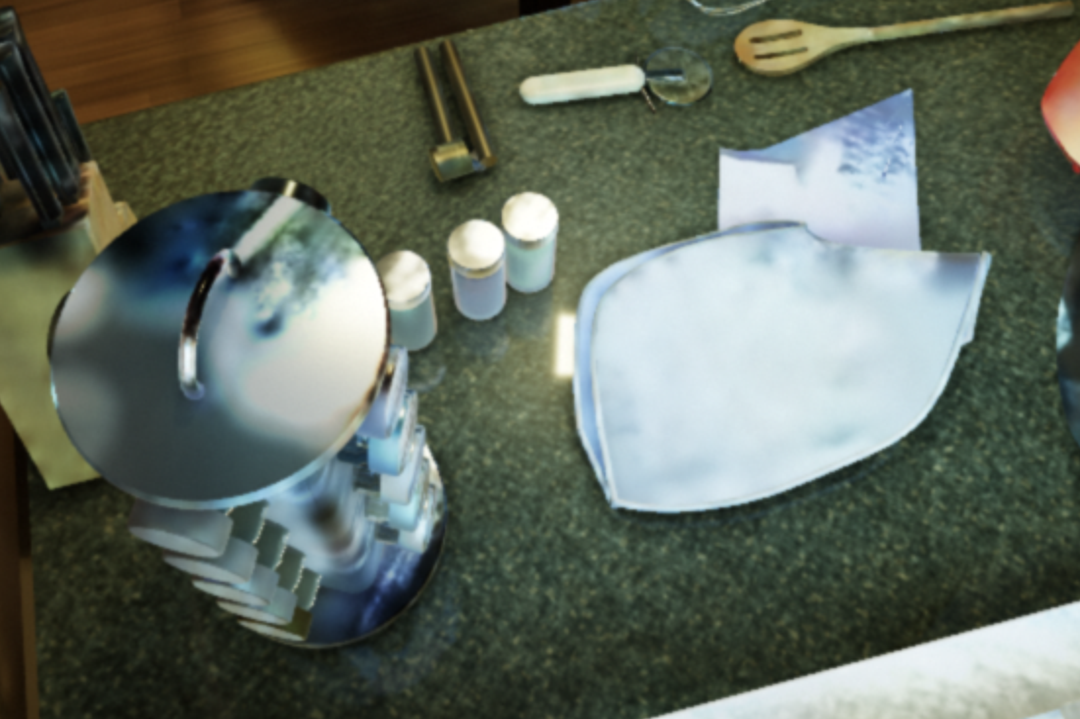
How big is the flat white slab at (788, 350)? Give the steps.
True size ≈ 29.9 cm
Opposite edges: (574, 410), (979, 297)
Apparent size = √((979 − 574)² + (410 − 297)²) = 420 px
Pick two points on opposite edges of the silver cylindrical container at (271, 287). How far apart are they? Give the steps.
True size ≈ 13.3 cm
Opposite edges: (177, 507), (385, 296)
Apparent size = √((385 − 177)² + (507 − 296)²) = 296 px
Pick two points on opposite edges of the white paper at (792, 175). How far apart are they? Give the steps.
True size ≈ 16.3 cm
Opposite edges: (719, 179), (914, 169)
Apparent size = √((914 − 719)² + (179 − 169)²) = 195 px
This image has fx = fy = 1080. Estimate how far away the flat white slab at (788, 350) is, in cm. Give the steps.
Depth = focal length × true size ÷ apparent size = 1080 × 29.9 ÷ 420 = 76.9 cm
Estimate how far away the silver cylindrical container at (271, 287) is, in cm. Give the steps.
Depth = focal length × true size ÷ apparent size = 1080 × 13.3 ÷ 296 = 48.5 cm
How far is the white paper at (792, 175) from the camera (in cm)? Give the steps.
Depth = focal length × true size ÷ apparent size = 1080 × 16.3 ÷ 195 = 90.3 cm
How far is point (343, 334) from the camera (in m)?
0.51
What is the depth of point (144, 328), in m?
0.51
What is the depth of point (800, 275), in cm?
84.5
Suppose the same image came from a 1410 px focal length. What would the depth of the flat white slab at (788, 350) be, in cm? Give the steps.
Depth = focal length × true size ÷ apparent size = 1410 × 29.9 ÷ 420 = 100.4 cm
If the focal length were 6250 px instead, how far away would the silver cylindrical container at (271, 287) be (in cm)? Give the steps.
Depth = focal length × true size ÷ apparent size = 6250 × 13.3 ÷ 296 = 280.8 cm
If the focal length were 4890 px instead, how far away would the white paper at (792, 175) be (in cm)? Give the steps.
Depth = focal length × true size ÷ apparent size = 4890 × 16.3 ÷ 195 = 408.8 cm
